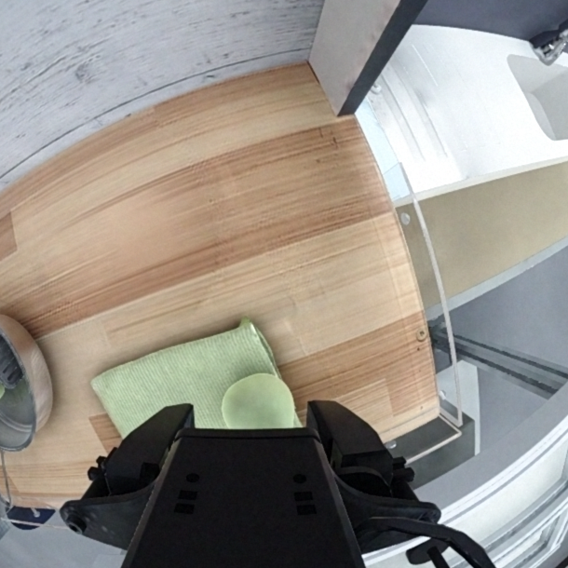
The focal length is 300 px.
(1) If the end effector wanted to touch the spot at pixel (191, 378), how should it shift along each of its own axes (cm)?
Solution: Left: 3.2 centimeters; up: 0.4 centimeters; forward: 3.9 centimeters.
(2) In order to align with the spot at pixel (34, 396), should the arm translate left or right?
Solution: Left.
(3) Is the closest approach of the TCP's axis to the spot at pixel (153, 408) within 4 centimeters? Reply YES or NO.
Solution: NO.
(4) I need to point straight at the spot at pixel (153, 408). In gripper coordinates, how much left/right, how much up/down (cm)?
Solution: Left: 5.7 centimeters; down: 1.6 centimeters.
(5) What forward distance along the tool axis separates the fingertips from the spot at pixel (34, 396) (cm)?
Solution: 2.1 centimeters.
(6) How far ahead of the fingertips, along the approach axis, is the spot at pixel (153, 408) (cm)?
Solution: 3.9 centimeters.
